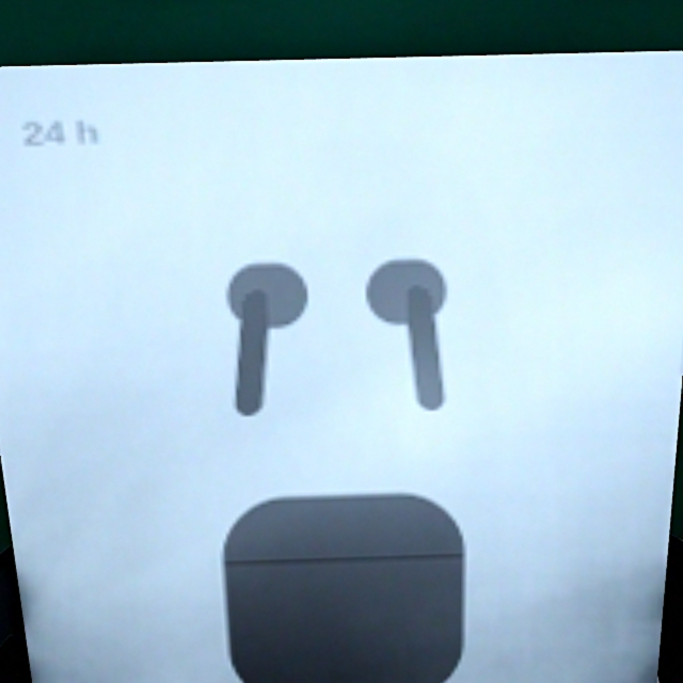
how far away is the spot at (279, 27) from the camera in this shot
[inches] 4.8 inches.
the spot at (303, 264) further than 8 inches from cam No.
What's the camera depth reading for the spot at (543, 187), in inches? 3.6 inches.
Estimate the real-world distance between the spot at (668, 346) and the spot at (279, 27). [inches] 3.3 inches.
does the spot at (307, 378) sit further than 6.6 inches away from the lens No.
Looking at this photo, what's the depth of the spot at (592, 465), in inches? 3.9 inches.
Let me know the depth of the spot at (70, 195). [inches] 3.6 inches.
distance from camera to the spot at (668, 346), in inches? 3.8 inches.
